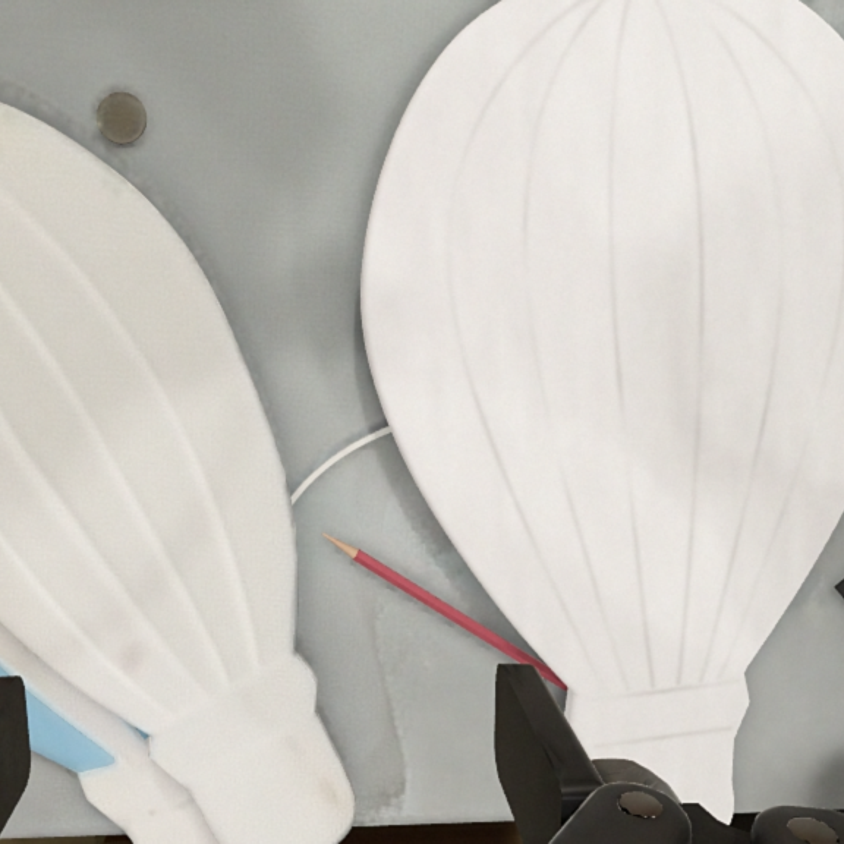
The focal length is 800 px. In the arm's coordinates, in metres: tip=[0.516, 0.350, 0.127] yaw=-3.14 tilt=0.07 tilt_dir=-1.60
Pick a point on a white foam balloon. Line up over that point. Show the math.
White foam balloon: at (27, 276)
Going straight down, the gripper lands at: (290, 483)
Error right in the picture ≈ -0.112 m
Error up in the picture ≈ 0.096 m
Picture right, in the arm's axes = (cos(yaw), sin(yaw)) = (cos(-3.14), sin(-3.14)) = (-1.000, -0.002)
Picture up, in the arm's axes = (-sin(yaw), cos(yaw)) = (0.002, -1.000)
Move = error right × picture right + error up × picture up = -0.112 × (-1.000, -0.002) + 0.096 × (0.002, -1.000) = (0.112, -0.096) m
New position = tip + move = (0.516, 0.350) + (0.112, -0.096) = (0.628, 0.254) m
Distance to move = √(0.112² + (-0.096)²) = 0.148 m
Lined up to begin with (within 0.02 m)? 0.148 ≥ 0.02, so no
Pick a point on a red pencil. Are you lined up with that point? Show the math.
Red pencil: at (380, 569)
Going straight down, the gripper lands at: (290, 483)
Error right in the picture ≈ 0.042 m
Error up in the picture ≈ -0.041 m
Picture right, in the arm's axes = (cos(yaw), sin(yaw)) = (cos(-3.14), sin(-3.14)) = (-1.000, -0.002)
Picture up, in the arm's axes = (-sin(yaw), cos(yaw)) = (0.002, -1.000)
Move = error right × picture right + error up × picture up = 0.042 × (-1.000, -0.002) + (-0.041) × (0.002, -1.000) = (-0.042, 0.041) m
New position = tip + move = (0.516, 0.350) + (-0.042, 0.041) = (0.474, 0.391) m
Distance to move = √((-0.042)² + 0.041²) = 0.059 m
Lined up (within 0.02 m)? 0.059 ≥ 0.02, so no
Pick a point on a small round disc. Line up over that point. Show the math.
Small round disc: at (122, 112)
Going straight down, the gripper lands at: (290, 483)
Error right in the picture ≈ -0.072 m
Error up in the picture ≈ 0.169 m
Picture right, in the arm's axes = (cos(yaw), sin(yaw)) = (cos(-3.14), sin(-3.14)) = (-1.000, -0.002)
Picture up, in the arm's axes = (-sin(yaw), cos(yaw)) = (0.002, -1.000)
Move = error right × picture right + error up × picture up = -0.072 × (-1.000, -0.002) + 0.169 × (0.002, -1.000) = (0.072, -0.169) m
New position = tip + move = (0.516, 0.350) + (0.072, -0.169) = (0.588, 0.181) m
Distance to move = √(0.072² + (-0.169)²) = 0.184 m
Lined up to begin with (within 0.02 m)? 0.184 ≥ 0.02, so no
